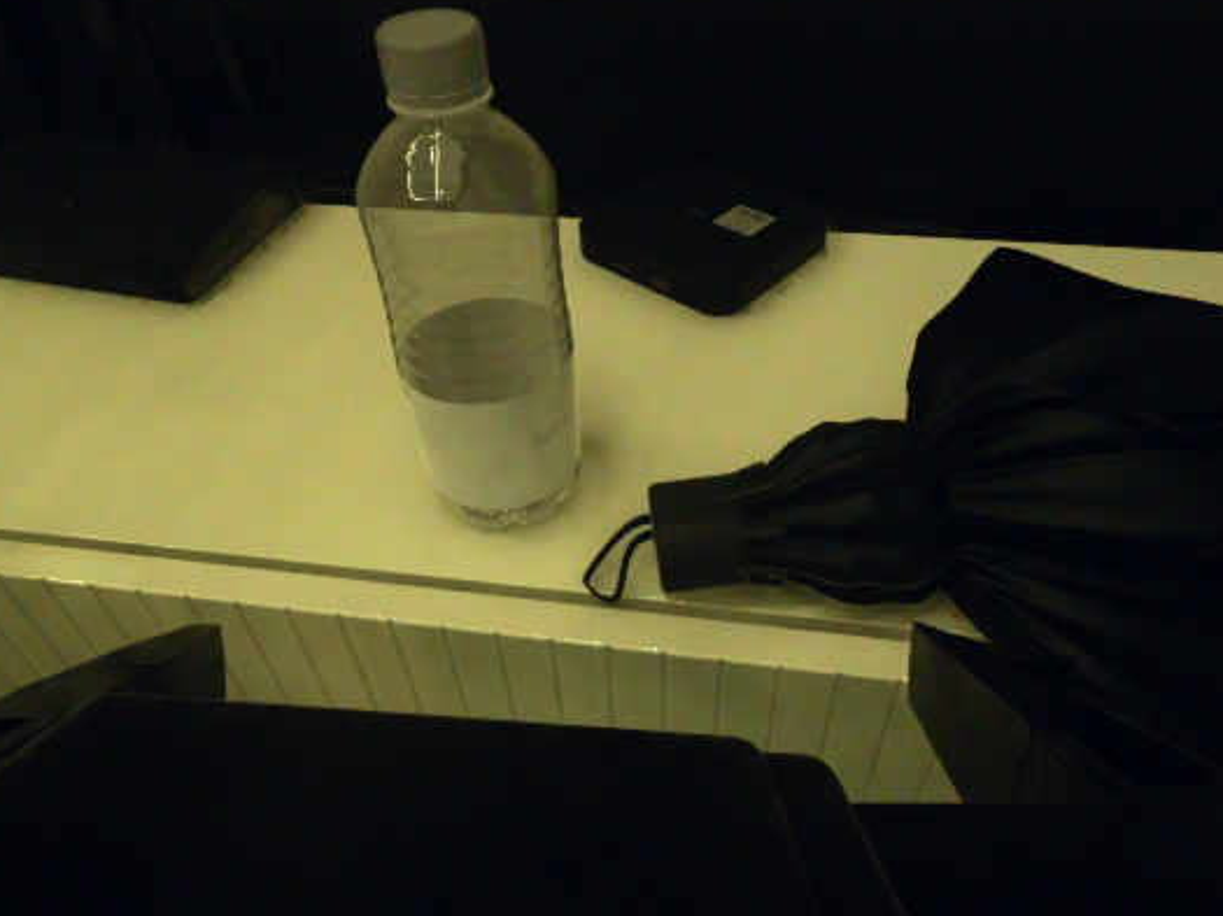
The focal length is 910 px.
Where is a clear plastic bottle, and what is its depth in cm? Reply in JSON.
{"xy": [495, 460], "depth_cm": 34.5}
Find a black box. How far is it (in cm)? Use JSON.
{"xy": [667, 248], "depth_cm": 50.0}
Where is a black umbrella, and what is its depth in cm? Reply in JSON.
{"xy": [1175, 537], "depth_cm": 29.9}
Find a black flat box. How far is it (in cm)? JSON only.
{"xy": [3, 217], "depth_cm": 52.9}
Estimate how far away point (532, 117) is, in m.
0.58
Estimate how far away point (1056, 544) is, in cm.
31.7
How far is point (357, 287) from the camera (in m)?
0.52
